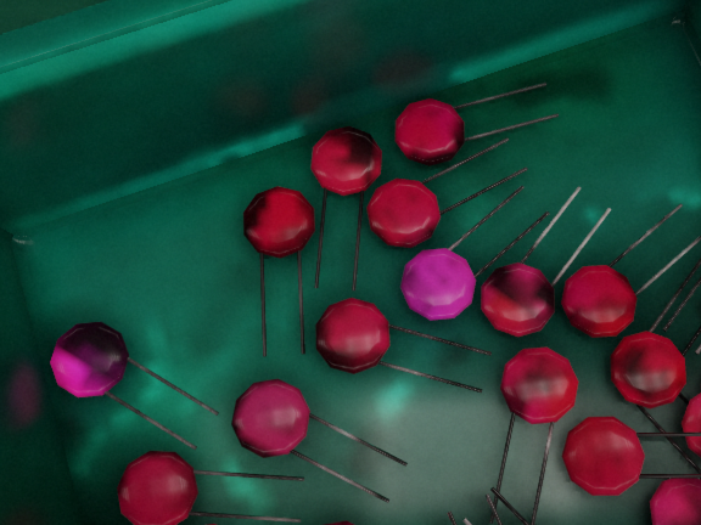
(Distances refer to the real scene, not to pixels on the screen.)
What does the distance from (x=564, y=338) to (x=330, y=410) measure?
0.064m

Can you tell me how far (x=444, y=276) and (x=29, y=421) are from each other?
109 mm

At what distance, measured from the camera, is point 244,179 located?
0.782ft

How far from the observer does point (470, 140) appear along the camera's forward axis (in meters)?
0.235

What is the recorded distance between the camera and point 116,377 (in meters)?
0.222

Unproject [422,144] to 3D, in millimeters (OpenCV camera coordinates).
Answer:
(20, -32, 232)

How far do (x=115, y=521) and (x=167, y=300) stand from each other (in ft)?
0.189

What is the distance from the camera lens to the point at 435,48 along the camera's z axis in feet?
0.729

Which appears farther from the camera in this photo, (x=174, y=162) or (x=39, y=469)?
(x=174, y=162)

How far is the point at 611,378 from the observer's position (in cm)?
21.5

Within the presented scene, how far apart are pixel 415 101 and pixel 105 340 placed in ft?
0.348

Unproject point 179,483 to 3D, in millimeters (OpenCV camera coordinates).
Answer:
(-42, 55, 213)

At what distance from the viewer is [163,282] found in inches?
9.14

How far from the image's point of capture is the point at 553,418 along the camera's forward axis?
21.3 centimetres

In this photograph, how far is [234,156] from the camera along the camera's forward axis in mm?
237

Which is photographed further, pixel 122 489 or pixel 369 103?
pixel 369 103

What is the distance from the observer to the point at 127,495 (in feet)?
0.698

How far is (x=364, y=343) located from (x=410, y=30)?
8.0 centimetres

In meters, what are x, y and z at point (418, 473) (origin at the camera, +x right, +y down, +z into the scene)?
(0.017, 0.054, 0.216)

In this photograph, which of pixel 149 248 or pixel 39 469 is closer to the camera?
pixel 39 469

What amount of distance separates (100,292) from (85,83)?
62 millimetres
